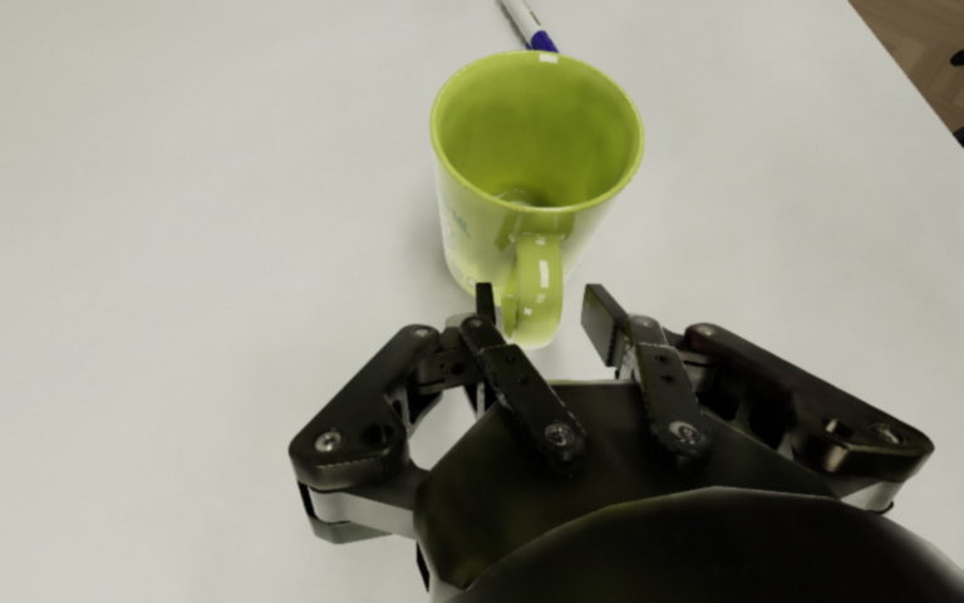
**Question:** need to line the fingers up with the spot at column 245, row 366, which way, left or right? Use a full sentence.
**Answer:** The lateral correction needed for the spot at column 245, row 366 is to the left.

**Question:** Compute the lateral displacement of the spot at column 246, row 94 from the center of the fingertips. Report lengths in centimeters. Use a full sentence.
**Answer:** Taken left-right from the claw, the spot at column 246, row 94 is located 19.7 cm to the left.

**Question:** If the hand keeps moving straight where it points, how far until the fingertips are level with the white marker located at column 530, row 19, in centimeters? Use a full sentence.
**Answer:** Depth-wise, along the approach, the white marker located at column 530, row 19 lies in front of the fingers by 20.6 cm.

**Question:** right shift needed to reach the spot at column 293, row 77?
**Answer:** no

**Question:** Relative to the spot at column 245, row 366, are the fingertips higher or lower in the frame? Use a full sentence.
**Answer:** The fingertips are higher in the frame.

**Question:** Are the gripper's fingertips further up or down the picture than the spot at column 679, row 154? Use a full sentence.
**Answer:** The gripper's fingertips are further down in the picture.

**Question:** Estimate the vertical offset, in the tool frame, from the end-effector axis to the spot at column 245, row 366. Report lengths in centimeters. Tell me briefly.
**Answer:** Move the gripper 4.1 cm down.

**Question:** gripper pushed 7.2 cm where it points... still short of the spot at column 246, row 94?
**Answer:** yes

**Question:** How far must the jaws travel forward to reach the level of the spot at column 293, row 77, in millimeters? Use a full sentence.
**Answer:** Along the tool axis, the spot at column 293, row 77 sits beyond the tool tip by 173 mm.

